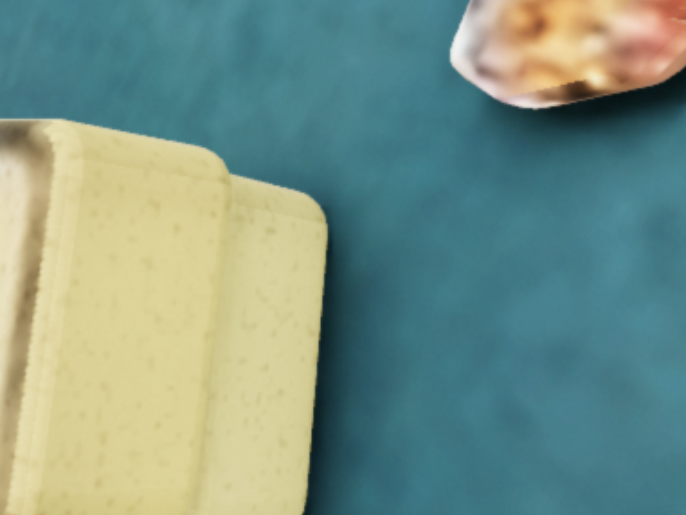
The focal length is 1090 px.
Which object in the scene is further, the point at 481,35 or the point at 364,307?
the point at 364,307

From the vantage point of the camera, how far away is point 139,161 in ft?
0.572

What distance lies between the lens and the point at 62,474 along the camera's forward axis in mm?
168

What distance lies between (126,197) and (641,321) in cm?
8.3

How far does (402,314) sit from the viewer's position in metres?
0.201

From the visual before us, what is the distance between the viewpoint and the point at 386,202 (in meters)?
0.206

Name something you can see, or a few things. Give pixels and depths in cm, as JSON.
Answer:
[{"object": "small orange packet", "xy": [569, 45], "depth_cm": 16.4}, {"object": "yellow block", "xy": [89, 308], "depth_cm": 16.9}]

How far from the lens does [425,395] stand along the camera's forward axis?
7.69 inches

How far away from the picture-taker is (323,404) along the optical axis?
8.36 inches

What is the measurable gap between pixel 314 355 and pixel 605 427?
0.063m

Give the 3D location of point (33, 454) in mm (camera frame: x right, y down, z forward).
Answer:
(-46, 29, 165)

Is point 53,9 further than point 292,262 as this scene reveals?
Yes

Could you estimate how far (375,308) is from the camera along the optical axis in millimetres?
205

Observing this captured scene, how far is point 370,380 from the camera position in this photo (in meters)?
0.205

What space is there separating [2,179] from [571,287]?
9.3 cm

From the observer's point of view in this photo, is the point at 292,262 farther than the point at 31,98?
No

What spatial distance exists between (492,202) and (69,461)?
0.081 m

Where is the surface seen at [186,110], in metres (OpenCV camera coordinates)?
(-0.036, -0.034, 0.250)
